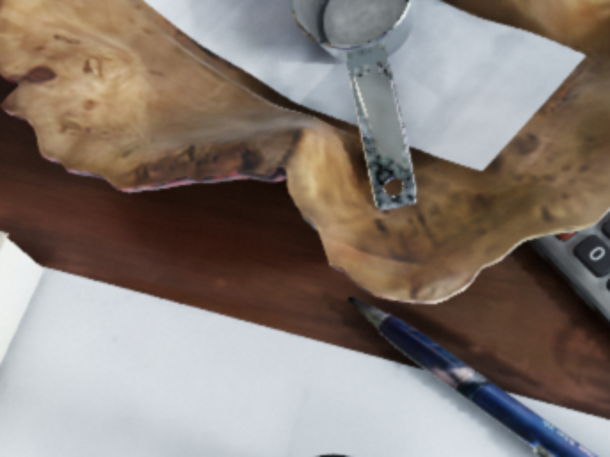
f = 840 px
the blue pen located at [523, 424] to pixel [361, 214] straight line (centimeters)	9.3
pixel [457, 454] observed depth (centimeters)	31.0
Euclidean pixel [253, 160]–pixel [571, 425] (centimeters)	15.0
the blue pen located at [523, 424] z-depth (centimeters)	30.2
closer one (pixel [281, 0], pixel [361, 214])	pixel [361, 214]
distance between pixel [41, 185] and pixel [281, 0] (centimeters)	13.9
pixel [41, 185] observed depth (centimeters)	37.5
